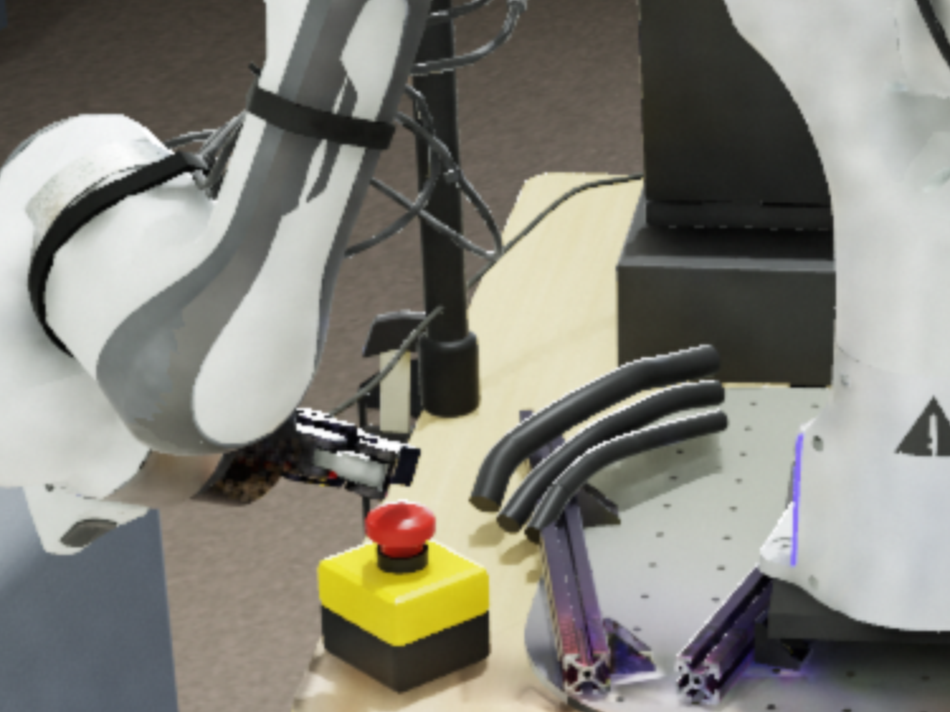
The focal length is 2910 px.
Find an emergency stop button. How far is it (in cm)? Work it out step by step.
Position in the image: (391, 637)
Edges: (348, 550), (465, 667)
Size in pixels = √((465 − 348)² + (667 − 550)²) = 165 px
Actual size ≈ 9.2 cm
Distance from the camera = focal length × actual size / size in pixels = 2910 × 9.2 / 165 = 162.3 cm
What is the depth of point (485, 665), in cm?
161.2
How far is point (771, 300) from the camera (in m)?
1.934
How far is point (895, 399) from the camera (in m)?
1.522
